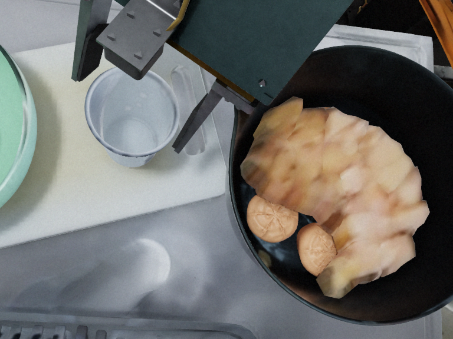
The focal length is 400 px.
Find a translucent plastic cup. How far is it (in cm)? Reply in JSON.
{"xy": [148, 103], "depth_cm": 35.0}
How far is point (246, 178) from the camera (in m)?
0.358
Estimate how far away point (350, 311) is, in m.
0.310
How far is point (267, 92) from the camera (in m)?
0.208
